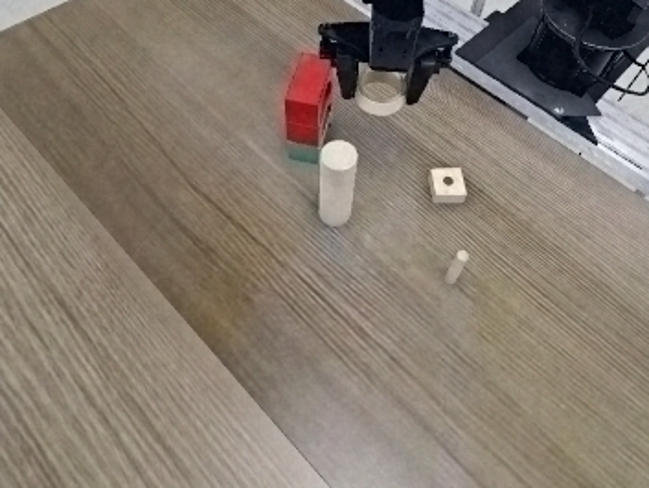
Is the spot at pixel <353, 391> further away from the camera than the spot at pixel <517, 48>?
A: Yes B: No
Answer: B
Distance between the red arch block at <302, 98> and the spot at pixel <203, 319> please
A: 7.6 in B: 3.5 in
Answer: A
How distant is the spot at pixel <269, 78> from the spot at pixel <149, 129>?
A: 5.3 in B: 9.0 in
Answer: A
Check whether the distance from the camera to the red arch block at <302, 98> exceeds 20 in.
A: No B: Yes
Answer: A
